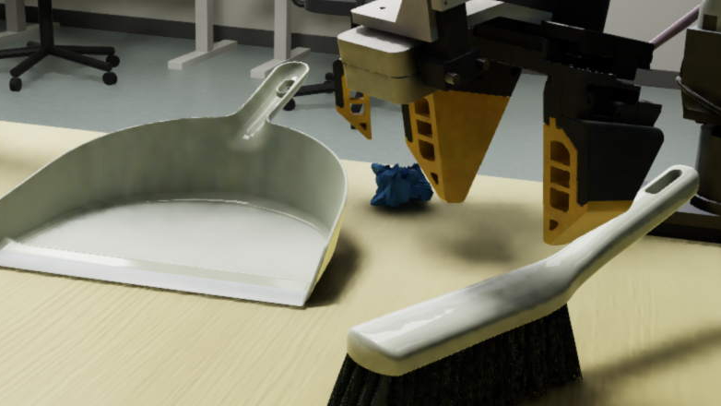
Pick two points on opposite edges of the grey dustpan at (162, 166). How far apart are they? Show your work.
Physical size ≈ 20.1 cm
Endpoints: (63, 153), (347, 191)
Size in the image = √((347 - 63)² + (191 - 153)²) = 287 px
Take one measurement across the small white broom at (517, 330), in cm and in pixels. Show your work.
Physical size ≈ 6.6 cm
Endpoints: (490, 277), (547, 390)
Size in the image = √((547 - 490)² + (390 - 277)²) = 127 px
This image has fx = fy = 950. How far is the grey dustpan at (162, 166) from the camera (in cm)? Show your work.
Distance = focal length × physical size / size in the image = 950 × 20.1 / 287 = 66.5 cm
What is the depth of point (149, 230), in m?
0.653
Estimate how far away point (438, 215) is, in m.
0.733
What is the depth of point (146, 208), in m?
0.692
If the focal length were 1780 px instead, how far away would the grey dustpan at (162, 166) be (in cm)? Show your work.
Distance = focal length × physical size / size in the image = 1780 × 20.1 / 287 = 124.7 cm
